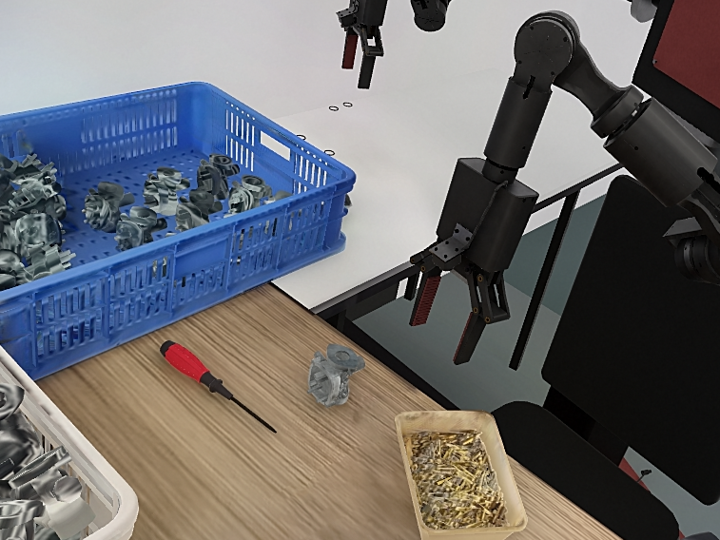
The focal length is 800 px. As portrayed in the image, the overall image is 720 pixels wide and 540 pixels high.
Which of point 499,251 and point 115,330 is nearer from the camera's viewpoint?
point 499,251

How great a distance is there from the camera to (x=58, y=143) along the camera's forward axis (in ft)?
4.248

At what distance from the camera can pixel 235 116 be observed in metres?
1.415

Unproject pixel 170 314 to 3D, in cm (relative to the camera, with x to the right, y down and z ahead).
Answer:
(-25.5, 6.0, 109.2)

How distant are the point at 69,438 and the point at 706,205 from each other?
2.216 feet

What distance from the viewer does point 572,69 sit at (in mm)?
819

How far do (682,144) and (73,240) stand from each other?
34.09 inches

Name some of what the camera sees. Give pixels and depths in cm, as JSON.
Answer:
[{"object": "grey metal component", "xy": [57, 496], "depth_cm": 67.1}]

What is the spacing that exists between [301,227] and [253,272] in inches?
3.89

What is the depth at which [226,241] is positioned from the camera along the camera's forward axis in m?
1.105

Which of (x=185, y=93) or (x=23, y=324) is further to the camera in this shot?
(x=185, y=93)

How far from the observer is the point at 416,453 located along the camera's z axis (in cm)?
92.6

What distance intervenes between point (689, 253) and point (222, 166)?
75.9 centimetres

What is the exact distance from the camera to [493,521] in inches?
33.88

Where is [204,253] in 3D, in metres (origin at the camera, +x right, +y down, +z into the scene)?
(-0.208, -0.022, 1.087)

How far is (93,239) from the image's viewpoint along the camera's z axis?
1224mm

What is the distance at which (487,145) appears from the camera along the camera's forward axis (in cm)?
84.0
